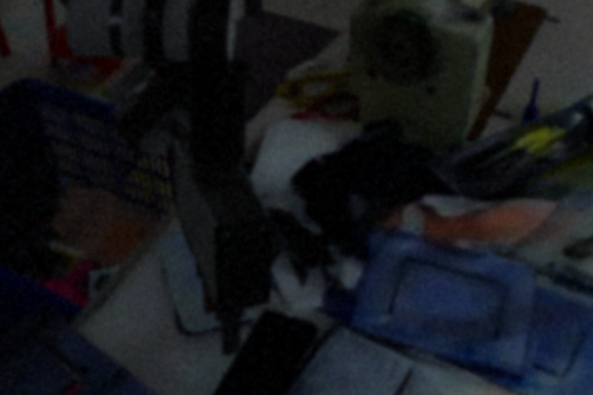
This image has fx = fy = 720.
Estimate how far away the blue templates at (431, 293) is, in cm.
76.2
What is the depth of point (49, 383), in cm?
64.9
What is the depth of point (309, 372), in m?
0.671
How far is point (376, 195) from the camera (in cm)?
81.3
